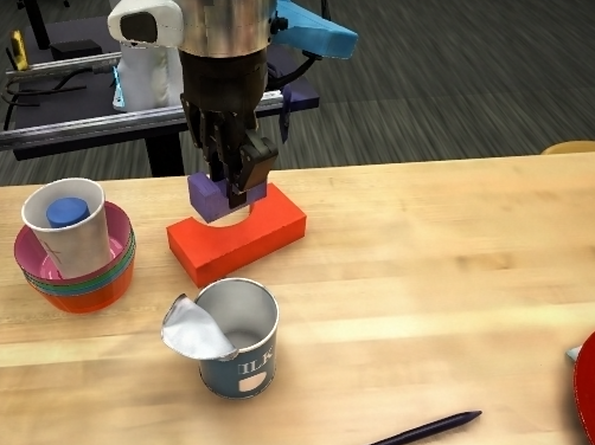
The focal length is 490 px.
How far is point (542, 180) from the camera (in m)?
0.678
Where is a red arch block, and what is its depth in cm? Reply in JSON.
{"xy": [263, 226], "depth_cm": 57.2}
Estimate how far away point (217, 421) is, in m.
0.445
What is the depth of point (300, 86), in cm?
104.4
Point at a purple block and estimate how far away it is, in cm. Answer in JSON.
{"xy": [209, 199], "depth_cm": 49.0}
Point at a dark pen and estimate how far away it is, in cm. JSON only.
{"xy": [405, 438], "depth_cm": 41.9}
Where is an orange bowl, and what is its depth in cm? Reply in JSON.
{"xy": [95, 302], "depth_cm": 51.3}
